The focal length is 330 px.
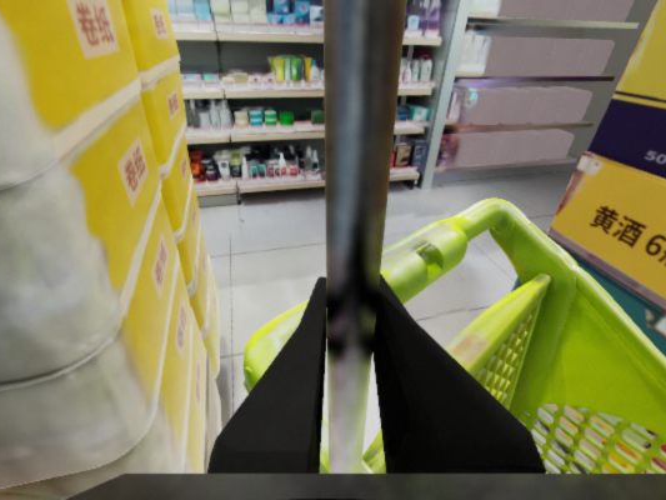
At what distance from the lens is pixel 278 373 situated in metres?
0.08

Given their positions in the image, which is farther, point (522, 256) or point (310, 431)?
point (522, 256)

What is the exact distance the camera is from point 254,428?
68mm

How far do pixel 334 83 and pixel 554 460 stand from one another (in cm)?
58.9

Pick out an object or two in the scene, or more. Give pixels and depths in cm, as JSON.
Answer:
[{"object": "lime green shopping basket", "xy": [564, 338], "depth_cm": 40.0}]

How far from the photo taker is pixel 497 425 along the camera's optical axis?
66mm

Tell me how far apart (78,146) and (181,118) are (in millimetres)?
549

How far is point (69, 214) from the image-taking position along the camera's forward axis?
0.20m

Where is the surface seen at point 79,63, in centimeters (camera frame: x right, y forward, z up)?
(-18.6, 23.8, 13.6)

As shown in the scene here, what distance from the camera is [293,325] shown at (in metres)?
0.23

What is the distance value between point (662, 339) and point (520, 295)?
52.0cm

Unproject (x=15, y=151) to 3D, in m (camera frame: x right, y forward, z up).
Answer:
(-0.157, 0.161, 0.048)

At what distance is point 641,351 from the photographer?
33.6 cm

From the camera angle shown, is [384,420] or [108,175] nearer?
[384,420]

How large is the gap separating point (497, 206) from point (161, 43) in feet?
1.97

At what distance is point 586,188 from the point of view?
0.73m

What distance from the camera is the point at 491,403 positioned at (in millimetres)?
71

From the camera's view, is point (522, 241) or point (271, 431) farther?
point (522, 241)
